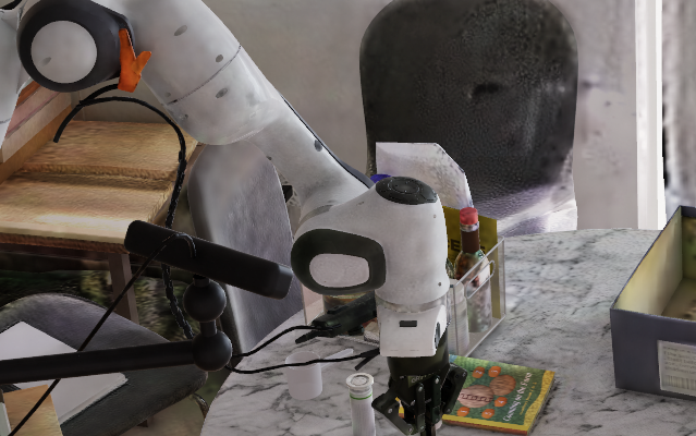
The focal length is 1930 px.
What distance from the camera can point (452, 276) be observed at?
259.2 cm

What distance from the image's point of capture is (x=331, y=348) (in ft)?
8.656

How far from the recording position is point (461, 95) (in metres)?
3.729

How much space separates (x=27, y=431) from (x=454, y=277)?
619 mm

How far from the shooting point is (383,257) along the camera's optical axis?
2.172 metres

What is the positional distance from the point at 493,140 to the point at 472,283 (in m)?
1.161

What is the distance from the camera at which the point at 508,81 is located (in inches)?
145.87

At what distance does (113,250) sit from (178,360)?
1.961 metres

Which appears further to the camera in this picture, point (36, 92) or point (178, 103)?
point (36, 92)

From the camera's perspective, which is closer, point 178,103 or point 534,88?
point 178,103

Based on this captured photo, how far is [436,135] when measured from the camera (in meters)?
3.744

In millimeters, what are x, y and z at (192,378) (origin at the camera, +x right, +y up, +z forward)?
(-253, -261, 3136)

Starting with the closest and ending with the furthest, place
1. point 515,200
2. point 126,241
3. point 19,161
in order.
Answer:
point 126,241 → point 515,200 → point 19,161

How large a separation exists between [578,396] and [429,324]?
37.5 cm

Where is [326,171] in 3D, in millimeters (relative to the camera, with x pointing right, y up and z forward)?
(-26, 54, 2265)

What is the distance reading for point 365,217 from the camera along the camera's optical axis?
7.106 feet

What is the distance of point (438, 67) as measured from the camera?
3.721m
